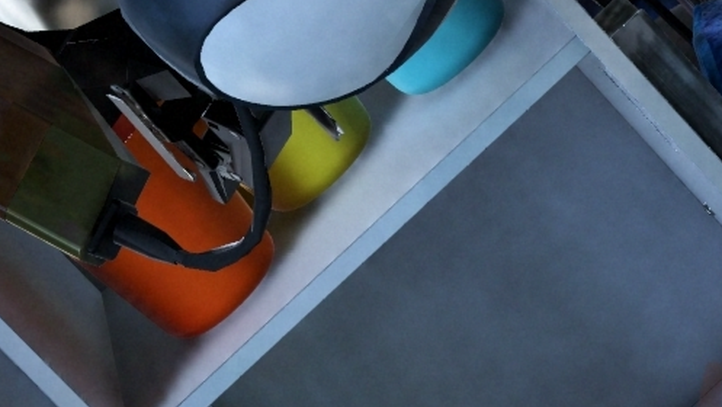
Q: Which is farther away in this picture, the spot at x=329, y=285 or the spot at x=504, y=308?
1: the spot at x=504, y=308
2: the spot at x=329, y=285
A: 1: the spot at x=504, y=308
Q: For this image, determine the depth of the spot at x=5, y=233.
1: 2.48 meters
2: 0.87 meters
3: 0.52 meters
4: 1.47 meters
A: 4: 1.47 meters
Q: Distance from camera to the spot at x=667, y=182 minus distance to the spot at x=185, y=164: what is it?
1: 0.26 meters
2: 0.17 meters
A: 1: 0.26 meters
Q: which is nearer, the spot at x=629, y=185 or the spot at x=177, y=317
1: the spot at x=629, y=185
2: the spot at x=177, y=317
A: 2: the spot at x=177, y=317
Q: What's the as-the-crow-flies distance from the spot at x=177, y=317 to the spot at x=329, y=285?
1: 0.26 meters
2: 0.17 meters
3: 0.08 meters
4: 0.12 meters
A: 3: 0.08 meters
Q: How far is the spot at x=504, y=308 away from the spot at x=629, y=185?
1: 0.05 meters
2: 0.08 meters
A: 2: 0.08 meters
